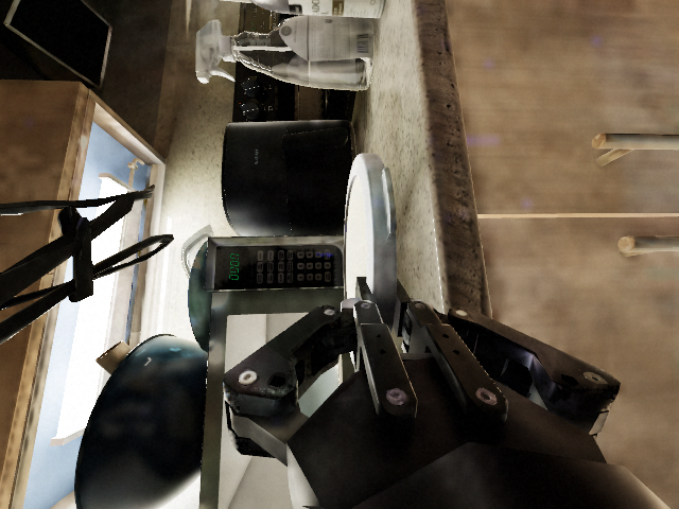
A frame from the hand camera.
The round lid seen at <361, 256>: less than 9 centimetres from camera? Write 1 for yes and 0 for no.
0

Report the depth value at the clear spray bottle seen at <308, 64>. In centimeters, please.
37.9

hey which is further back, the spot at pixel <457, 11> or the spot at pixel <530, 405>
spot at pixel <457, 11>

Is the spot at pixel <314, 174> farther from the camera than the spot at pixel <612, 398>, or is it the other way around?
spot at pixel <314, 174>

